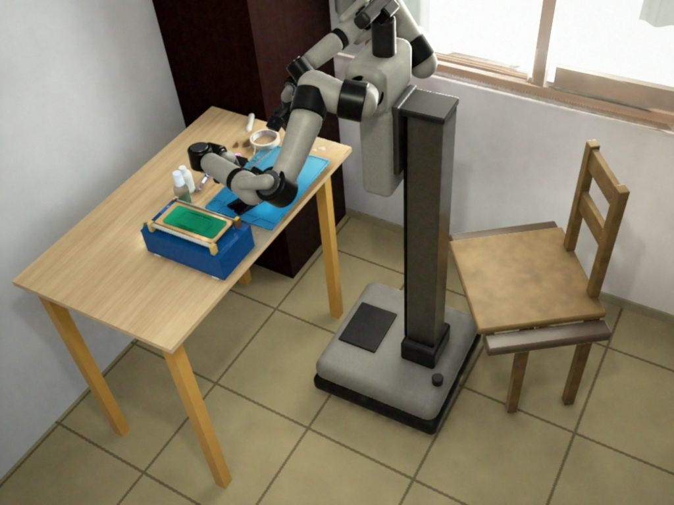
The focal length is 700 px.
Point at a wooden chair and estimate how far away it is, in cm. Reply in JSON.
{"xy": [487, 265], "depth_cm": 230.2}
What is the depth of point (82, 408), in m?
2.662
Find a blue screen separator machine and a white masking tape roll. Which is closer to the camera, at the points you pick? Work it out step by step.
Blue screen separator machine: pixel (190, 227), depth ≈ 190.3 cm
White masking tape roll: pixel (271, 144), depth ≈ 232.2 cm
Compare the depths: 190.3 < 232.2
Closer: blue screen separator machine
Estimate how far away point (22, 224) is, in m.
2.203
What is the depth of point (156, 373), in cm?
275.4
